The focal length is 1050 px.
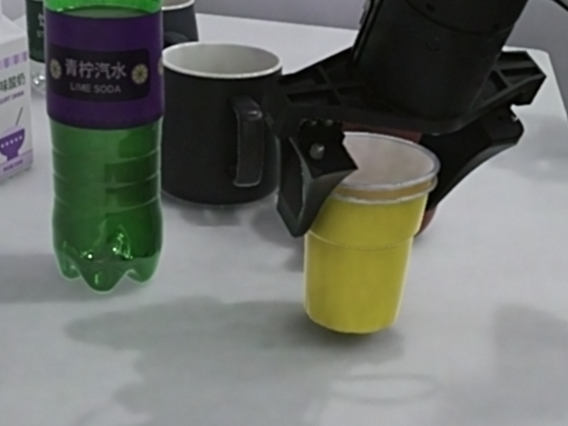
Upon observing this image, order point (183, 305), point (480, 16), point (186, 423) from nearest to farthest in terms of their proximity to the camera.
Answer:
1. point (480, 16)
2. point (186, 423)
3. point (183, 305)

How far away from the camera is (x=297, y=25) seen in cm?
118.2

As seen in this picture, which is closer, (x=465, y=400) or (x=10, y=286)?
(x=465, y=400)

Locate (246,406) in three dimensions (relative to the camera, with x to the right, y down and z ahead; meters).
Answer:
(-0.018, 0.092, 0.495)

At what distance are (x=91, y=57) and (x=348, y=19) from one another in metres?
0.697

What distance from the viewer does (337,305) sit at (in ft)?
1.756

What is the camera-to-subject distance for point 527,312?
596 millimetres

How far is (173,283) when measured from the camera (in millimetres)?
604

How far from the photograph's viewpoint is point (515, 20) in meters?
0.437

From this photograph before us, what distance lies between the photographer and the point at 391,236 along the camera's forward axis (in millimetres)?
515

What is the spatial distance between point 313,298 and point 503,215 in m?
0.227

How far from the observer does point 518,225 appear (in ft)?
2.320

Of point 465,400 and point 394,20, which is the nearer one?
point 394,20

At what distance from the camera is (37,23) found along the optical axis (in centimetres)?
87.6

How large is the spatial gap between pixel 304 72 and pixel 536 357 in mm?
205

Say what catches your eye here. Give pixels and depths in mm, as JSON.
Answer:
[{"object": "yellow cup", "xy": [338, 278], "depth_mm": 528}, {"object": "green soda bottle", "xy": [113, 216], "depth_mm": 565}]

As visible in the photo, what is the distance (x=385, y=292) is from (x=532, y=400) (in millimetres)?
90

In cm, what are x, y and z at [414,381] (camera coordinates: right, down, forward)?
(6.6, 8.4, 52.3)
